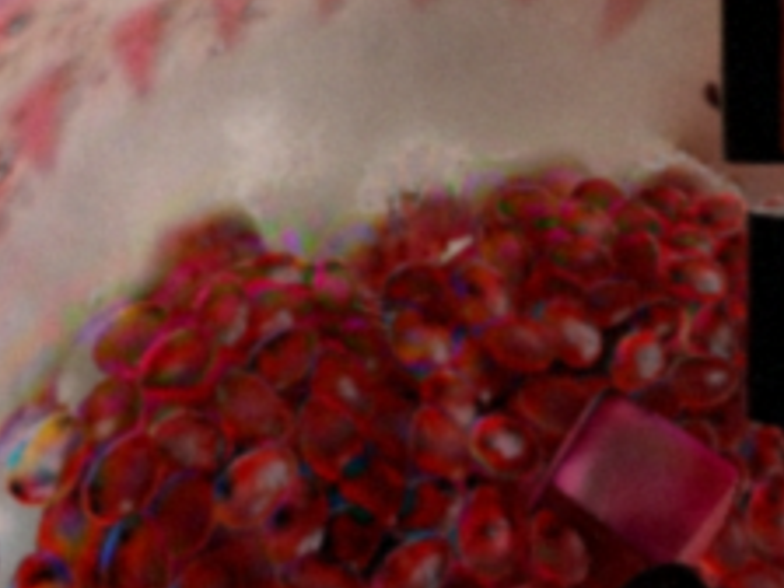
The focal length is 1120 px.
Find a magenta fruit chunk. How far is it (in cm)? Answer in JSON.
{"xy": [617, 484], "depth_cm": 12.9}
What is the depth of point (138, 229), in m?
0.138
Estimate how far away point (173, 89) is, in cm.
13.8
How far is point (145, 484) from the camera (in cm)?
11.9
